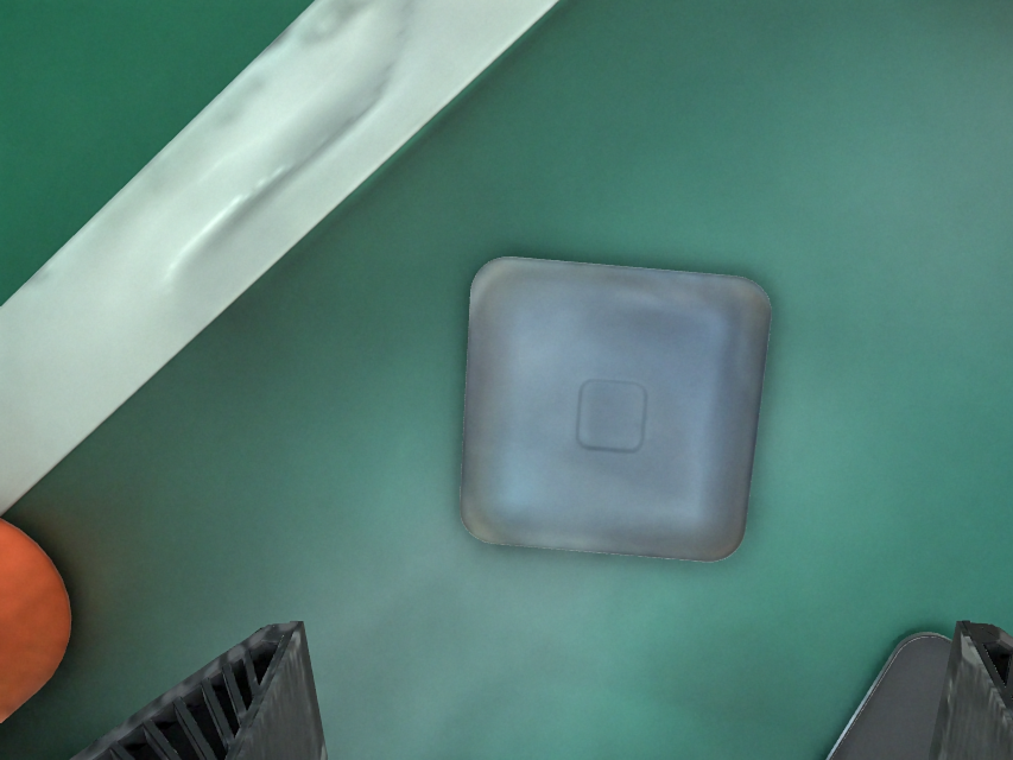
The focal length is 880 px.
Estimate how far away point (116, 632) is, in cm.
23.8
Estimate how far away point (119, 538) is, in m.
0.232
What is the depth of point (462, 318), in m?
0.219
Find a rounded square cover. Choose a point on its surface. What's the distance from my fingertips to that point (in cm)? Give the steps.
Where the fingertips would meet: pixel (627, 608), depth ≈ 13.7 cm
Rounded square cover: pixel (656, 442), depth ≈ 22.0 cm
Forward = object depth - fingertip depth = 22.0 - 13.7 = 8.3 cm
Right of the fingertips ≈ 0.9 cm
Down from the fingertips ≈ -2.0 cm
Distance = sqrt(forward^2 + right^2 + down^2) = sqrt(8.3^2 + 0.9^2 + (-2.0)^2) = 8.6 cm
